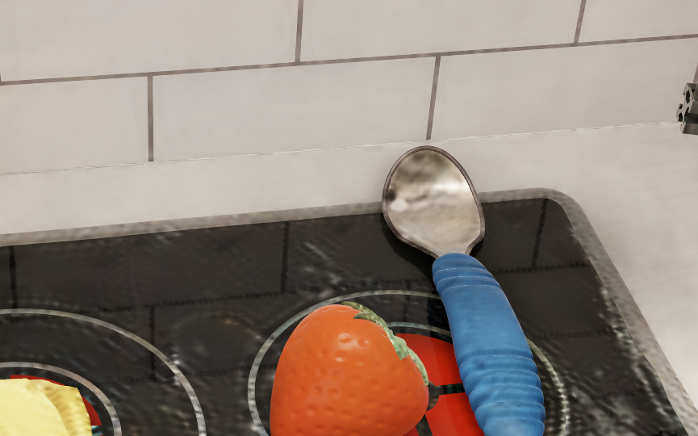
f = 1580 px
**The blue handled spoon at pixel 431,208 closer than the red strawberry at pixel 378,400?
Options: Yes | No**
No

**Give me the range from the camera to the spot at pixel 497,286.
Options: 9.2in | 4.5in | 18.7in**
18.7in

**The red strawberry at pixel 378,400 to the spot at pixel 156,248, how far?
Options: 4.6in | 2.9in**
4.6in

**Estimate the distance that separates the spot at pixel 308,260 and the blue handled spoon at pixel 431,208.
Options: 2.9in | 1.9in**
1.9in

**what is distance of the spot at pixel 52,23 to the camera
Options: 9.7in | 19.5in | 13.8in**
19.5in

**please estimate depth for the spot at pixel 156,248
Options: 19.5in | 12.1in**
19.5in

